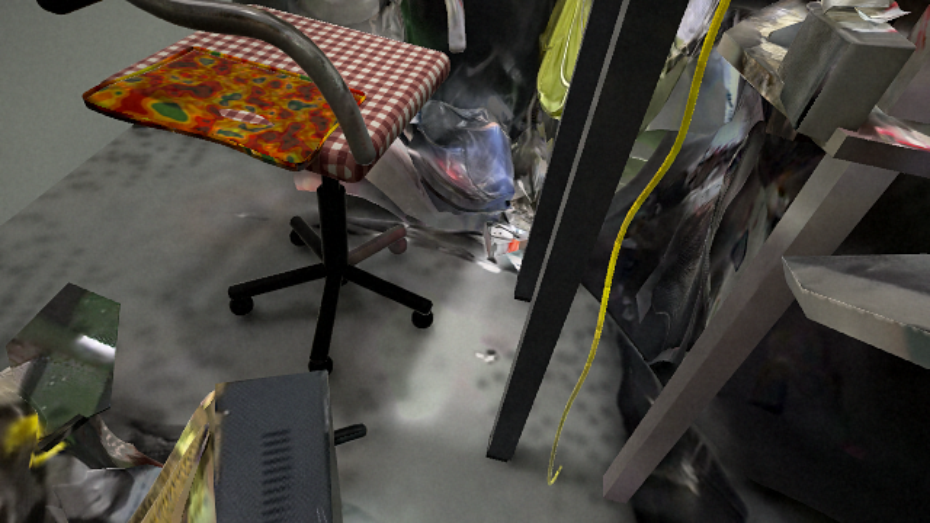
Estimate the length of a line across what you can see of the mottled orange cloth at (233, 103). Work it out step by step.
Actual span ≈ 27.8 cm
Edges: (130, 73), (332, 133)
Span in pixels = √((332 − 130)² + (133 − 73)²) = 211 px
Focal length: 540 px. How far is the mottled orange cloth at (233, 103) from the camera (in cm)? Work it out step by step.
Depth = focal length × actual span / span in pixels = 540 × 27.8 / 211 = 71.1 cm
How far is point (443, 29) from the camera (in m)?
1.253
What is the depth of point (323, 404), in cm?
50.1
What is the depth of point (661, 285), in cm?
109.9
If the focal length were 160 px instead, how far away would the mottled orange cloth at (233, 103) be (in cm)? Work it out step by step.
Depth = focal length × actual span / span in pixels = 160 × 27.8 / 211 = 21.1 cm
